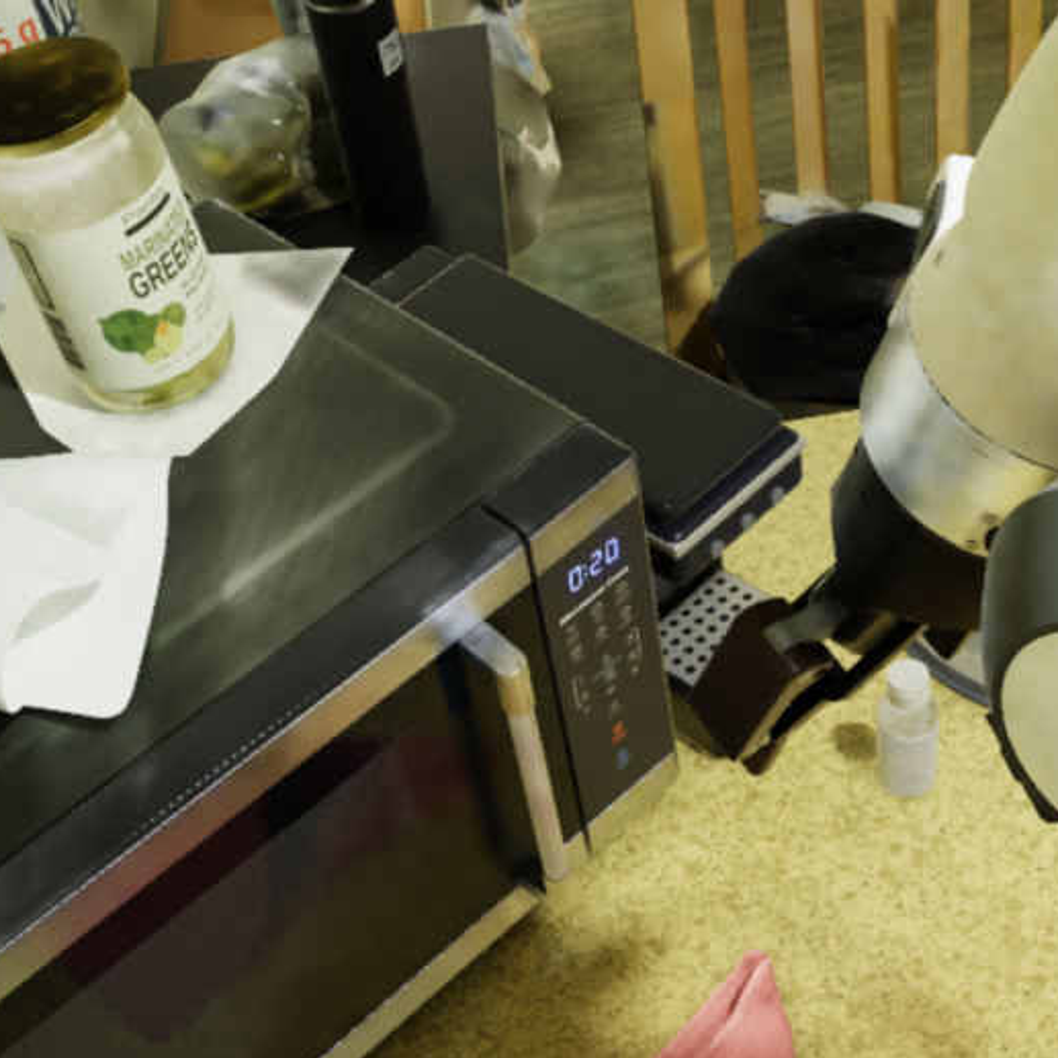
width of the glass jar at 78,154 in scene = 3.6 in
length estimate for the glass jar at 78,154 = 7.7 in
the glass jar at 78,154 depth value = 35.6 in
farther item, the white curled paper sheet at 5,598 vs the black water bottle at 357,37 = The black water bottle
